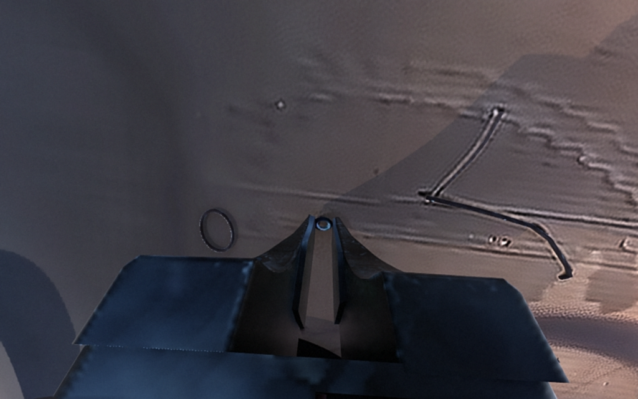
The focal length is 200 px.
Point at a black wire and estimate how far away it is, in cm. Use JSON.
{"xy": [480, 210], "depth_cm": 14.6}
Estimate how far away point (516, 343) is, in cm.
2.5
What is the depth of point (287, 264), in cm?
6.9
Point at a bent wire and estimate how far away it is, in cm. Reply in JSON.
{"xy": [473, 156], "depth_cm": 13.9}
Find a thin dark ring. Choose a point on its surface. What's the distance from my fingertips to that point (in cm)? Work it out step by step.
Where the fingertips would meet: at (323, 215), depth ≈ 14.1 cm
Thin dark ring: at (205, 241), depth ≈ 15.8 cm
Ahead = object depth - fingertip depth = 15.8 - 14.1 = 1.7 cm
Right of the fingertips ≈ -9.1 cm
Down from the fingertips ≈ 2.2 cm
Straight-line distance = sqrt(ahead^2 + right^2 + down^2) = sqrt(1.7^2 + (-9.1)^2 + 2.2^2) = 9.5 cm
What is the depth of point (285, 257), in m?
0.076
